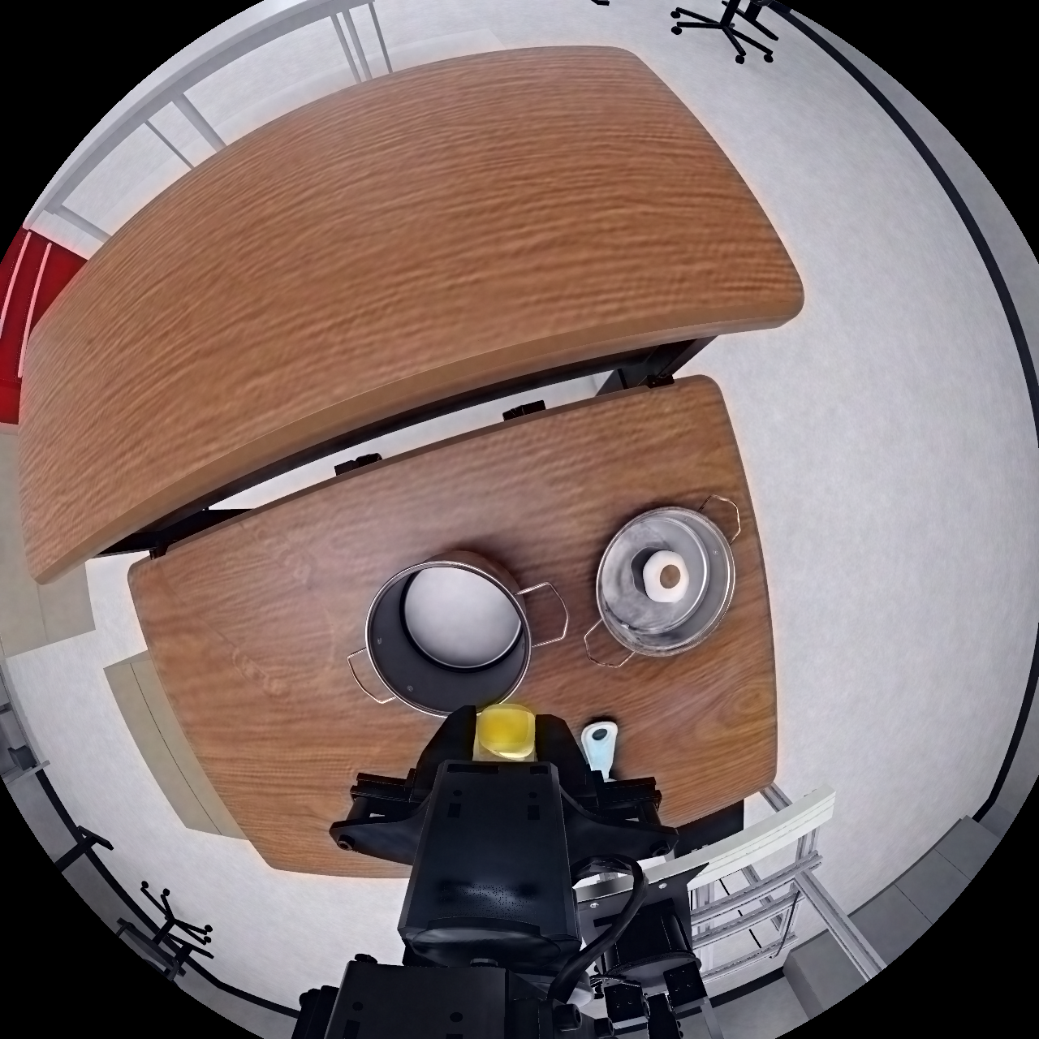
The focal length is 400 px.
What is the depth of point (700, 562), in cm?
27.7
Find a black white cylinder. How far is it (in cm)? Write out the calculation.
Pixel: (662, 575)
Endpoints: (659, 548), (659, 602)
Size in the image = 602 - 548 = 54 px
Physical size ≈ 3.5 cm
Distance from the camera = focal length · physical size / size in the image = 400 · 3.5 / 54 = 25.9 cm
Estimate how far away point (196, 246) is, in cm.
14.2
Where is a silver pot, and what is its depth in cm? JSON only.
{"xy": [614, 580], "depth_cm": 27.7}
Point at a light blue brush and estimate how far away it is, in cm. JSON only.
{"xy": [594, 754], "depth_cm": 28.0}
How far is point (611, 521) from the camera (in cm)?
27.7
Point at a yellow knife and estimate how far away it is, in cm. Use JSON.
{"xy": [513, 730], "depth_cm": 13.3}
